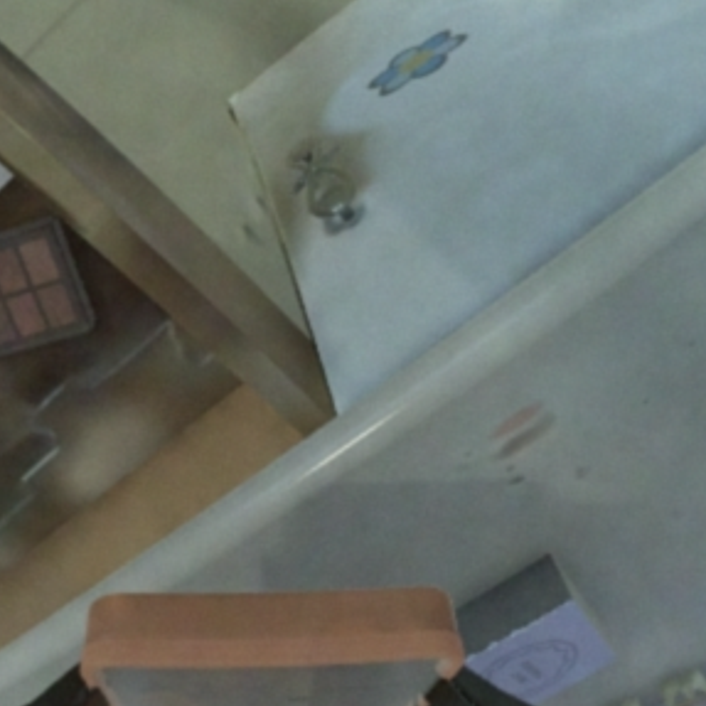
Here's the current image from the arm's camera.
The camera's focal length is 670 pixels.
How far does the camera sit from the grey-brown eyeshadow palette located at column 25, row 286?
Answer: 272 millimetres.
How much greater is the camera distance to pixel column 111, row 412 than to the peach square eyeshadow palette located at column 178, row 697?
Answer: 213 millimetres.
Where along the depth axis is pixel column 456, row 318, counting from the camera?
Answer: 204 millimetres.
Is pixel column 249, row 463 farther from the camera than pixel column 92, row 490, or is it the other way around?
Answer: Pixel column 92, row 490.
